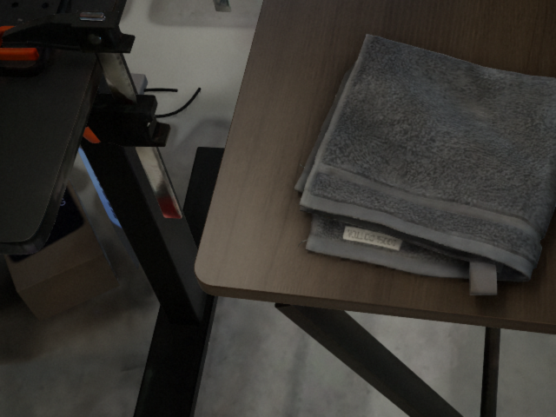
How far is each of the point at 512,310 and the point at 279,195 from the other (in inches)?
7.33

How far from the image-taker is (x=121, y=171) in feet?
3.22

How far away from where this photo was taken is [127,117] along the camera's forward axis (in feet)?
2.33

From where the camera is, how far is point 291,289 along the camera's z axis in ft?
2.04

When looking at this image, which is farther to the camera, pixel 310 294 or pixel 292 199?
pixel 292 199

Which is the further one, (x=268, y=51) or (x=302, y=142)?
(x=268, y=51)

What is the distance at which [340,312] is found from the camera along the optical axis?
2.273ft

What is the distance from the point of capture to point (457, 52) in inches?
28.44

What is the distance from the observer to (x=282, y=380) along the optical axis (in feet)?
4.40

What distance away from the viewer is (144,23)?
176.6cm

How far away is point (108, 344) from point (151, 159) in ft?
2.30

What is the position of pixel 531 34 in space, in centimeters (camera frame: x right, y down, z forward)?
(20.4, -14.1, 72.4)

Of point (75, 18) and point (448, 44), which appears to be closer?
point (75, 18)

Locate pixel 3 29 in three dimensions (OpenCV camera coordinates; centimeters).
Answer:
(-20.5, -13.4, 67.1)

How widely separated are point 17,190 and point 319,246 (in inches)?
8.34

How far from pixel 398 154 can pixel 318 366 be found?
74.8cm

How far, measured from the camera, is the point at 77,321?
1.43m
